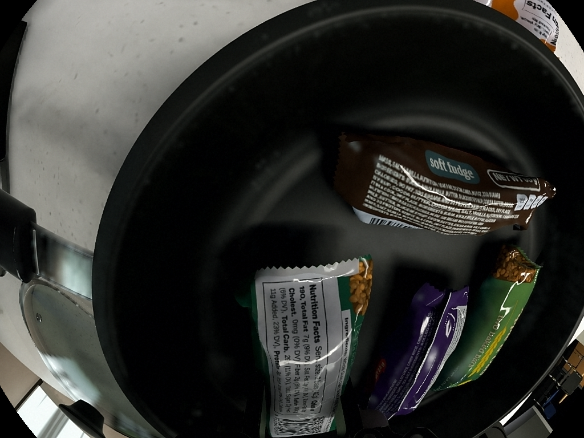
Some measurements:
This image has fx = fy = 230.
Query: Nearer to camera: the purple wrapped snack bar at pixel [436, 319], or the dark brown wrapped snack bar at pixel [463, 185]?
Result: dark brown wrapped snack bar
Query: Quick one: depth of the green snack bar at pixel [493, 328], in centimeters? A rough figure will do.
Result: 9
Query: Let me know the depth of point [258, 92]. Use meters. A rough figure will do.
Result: 0.04
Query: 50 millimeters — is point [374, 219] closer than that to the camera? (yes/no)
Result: No.
